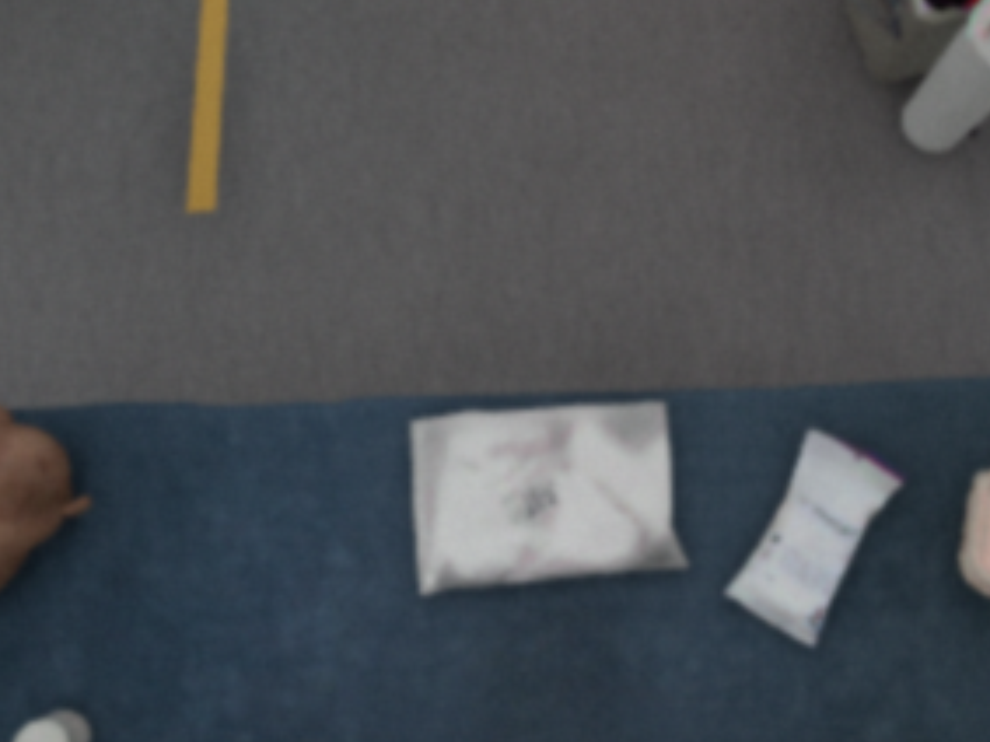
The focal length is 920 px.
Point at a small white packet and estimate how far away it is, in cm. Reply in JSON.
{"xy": [827, 533], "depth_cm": 98.3}
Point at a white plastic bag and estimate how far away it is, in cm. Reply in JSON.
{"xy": [519, 495], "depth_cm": 95.4}
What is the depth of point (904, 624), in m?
1.008
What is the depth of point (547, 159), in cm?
185.7
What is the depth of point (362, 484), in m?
0.980
